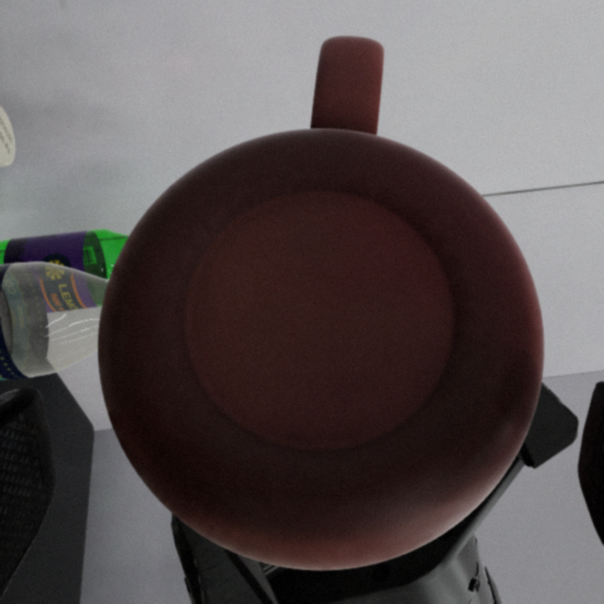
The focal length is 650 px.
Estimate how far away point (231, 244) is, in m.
0.12
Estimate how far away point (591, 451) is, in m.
0.12
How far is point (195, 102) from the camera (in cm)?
53.8
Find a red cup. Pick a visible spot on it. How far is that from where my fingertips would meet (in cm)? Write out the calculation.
Where the fingertips would meet: pixel (312, 428), depth ~ 12.2 cm
Red cup: pixel (238, 330), depth ~ 12.0 cm
Ahead = object depth - fingertip depth = 12.0 - 12.2 = -0.2 cm
Right of the fingertips ~ -1.4 cm
Down from the fingertips ~ -1.8 cm
Distance = sqrt(ahead**2 + right**2 + down**2) = sqrt((-0.2)**2 + (-1.4)**2 + (-1.8)**2) = 2.3 cm
